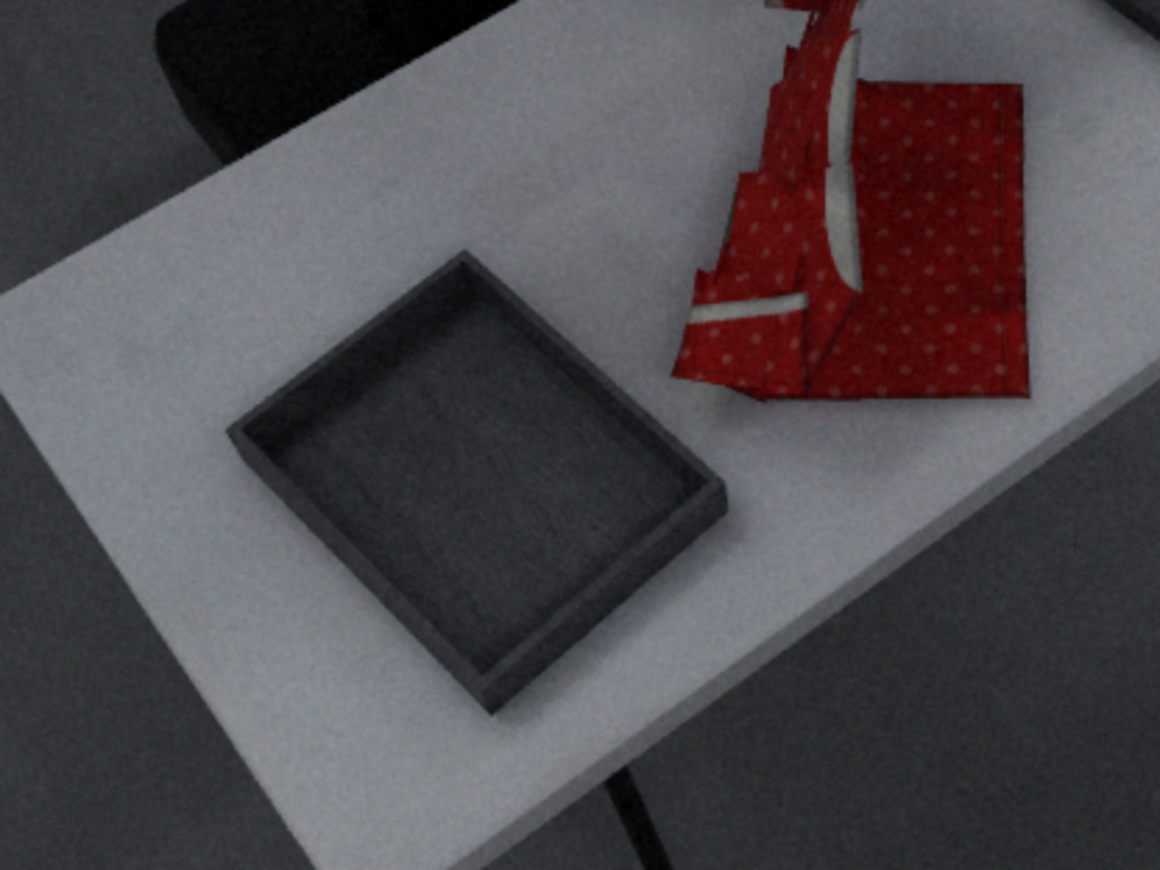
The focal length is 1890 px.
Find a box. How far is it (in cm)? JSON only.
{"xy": [430, 503], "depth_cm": 135.1}
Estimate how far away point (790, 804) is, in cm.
202.0
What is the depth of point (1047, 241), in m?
1.459
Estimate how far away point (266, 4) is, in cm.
225.7
